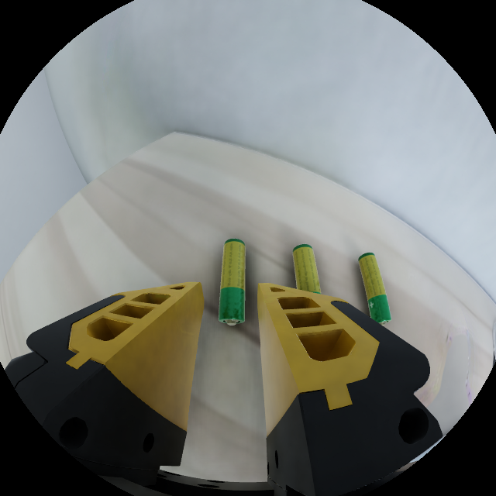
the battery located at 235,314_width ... 0.013m.
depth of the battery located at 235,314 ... 0.087m.
